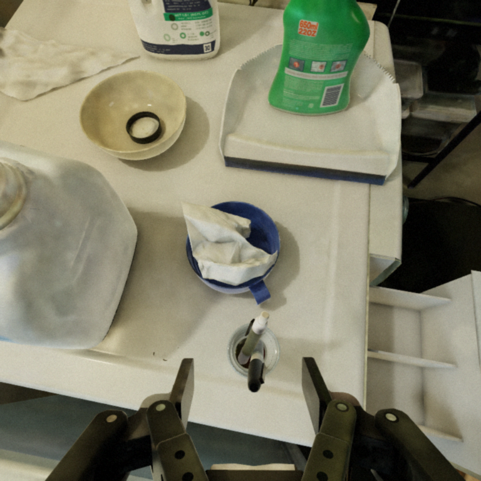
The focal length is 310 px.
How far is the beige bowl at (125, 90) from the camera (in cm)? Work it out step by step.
Real span ≈ 14.3 cm
Edges: (78, 114), (186, 114)
Apparent span = 186 − 78 = 108 px
Depth = focal length × real span ÷ apparent span = 310 × 14.3 ÷ 108 = 41.0 cm
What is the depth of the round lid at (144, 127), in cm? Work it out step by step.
Real span ≈ 5.0 cm
Edges: (127, 133), (160, 122)
Apparent span = √((160 − 127)² + (133 − 122)²) = 35 px
Depth = focal length × real span ÷ apparent span = 310 × 5.0 ÷ 35 = 44.3 cm
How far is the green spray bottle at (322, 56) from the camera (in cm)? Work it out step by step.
Real span ≈ 9.9 cm
Edges: (281, 49), (356, 63)
Apparent span = √((356 − 281)² + (63 − 49)²) = 76 px
Depth = focal length × real span ÷ apparent span = 310 × 9.9 ÷ 76 = 40.4 cm
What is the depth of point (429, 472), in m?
0.10
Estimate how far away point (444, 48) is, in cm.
113.0
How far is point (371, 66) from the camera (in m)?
0.46
